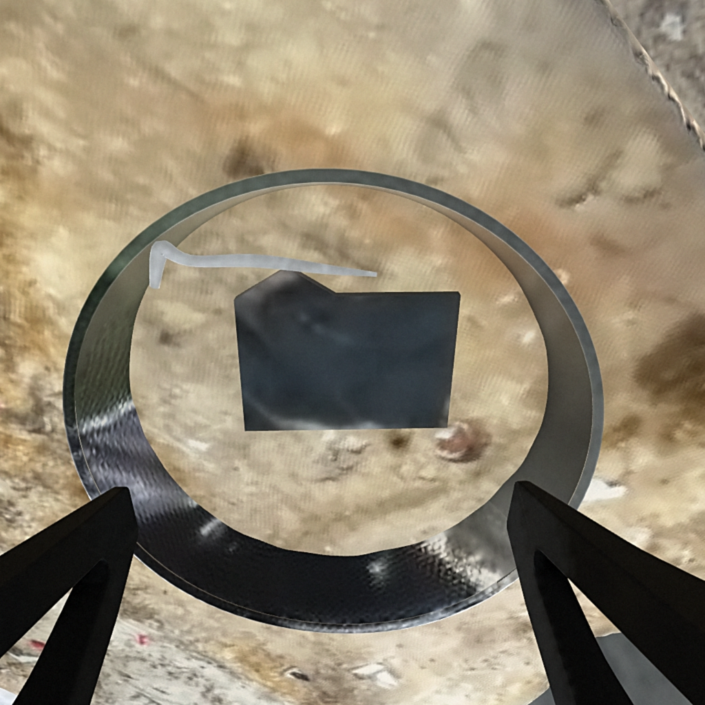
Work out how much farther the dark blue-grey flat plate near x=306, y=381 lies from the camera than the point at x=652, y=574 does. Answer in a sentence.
From the camera, the dark blue-grey flat plate near x=306, y=381 is more distant than the point at x=652, y=574 by 98 millimeters.
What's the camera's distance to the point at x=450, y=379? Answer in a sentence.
In this image, the depth of the point at x=450, y=379 is roughly 169 millimeters.
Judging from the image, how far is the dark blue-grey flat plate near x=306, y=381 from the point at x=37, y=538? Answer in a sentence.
The dark blue-grey flat plate near x=306, y=381 and the point at x=37, y=538 sit about 96 millimeters from each other.
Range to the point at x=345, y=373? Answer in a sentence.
Relative to the camera, the point at x=345, y=373 sits at a depth of 168 millimeters.
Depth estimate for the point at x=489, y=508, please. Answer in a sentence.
From the viewpoint of this photo, the point at x=489, y=508 is 209 millimeters away.
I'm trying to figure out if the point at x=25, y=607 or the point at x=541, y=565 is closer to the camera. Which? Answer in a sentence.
The point at x=25, y=607 and the point at x=541, y=565 differ in depth, and the closer of them is the point at x=25, y=607.
